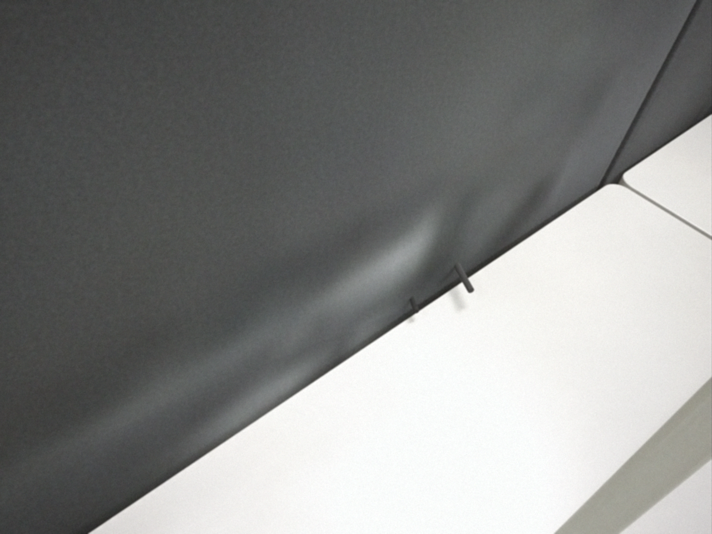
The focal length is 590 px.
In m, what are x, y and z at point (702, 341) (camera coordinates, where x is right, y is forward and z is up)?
(0.324, 0.551, -0.070)

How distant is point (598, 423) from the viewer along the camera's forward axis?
47.8 centimetres

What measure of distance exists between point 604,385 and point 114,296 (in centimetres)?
40.7

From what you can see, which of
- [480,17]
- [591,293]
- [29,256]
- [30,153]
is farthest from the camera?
[591,293]

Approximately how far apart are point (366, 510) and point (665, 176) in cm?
57.1

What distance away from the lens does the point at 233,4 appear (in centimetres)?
22.4

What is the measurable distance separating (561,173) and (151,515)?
0.478 m

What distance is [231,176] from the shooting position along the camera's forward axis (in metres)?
0.280

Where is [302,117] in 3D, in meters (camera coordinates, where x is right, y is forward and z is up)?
(-0.026, 0.288, 0.073)

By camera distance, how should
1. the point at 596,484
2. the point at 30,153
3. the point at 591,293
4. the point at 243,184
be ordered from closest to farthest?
the point at 30,153 < the point at 243,184 < the point at 596,484 < the point at 591,293

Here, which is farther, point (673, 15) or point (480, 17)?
point (673, 15)

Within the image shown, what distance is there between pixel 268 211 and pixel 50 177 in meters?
0.118

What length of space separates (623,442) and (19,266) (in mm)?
441

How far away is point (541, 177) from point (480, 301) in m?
0.133

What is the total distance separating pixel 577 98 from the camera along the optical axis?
0.506 m

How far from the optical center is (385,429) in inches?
17.83

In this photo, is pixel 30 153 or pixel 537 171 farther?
pixel 537 171

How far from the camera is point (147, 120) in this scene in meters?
0.230

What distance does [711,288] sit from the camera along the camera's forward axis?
602 mm

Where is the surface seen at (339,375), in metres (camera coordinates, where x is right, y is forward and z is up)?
(-0.013, 0.481, -0.088)

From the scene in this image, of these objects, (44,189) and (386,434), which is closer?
(44,189)

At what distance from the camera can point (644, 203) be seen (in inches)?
27.13

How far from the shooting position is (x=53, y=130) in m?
0.207
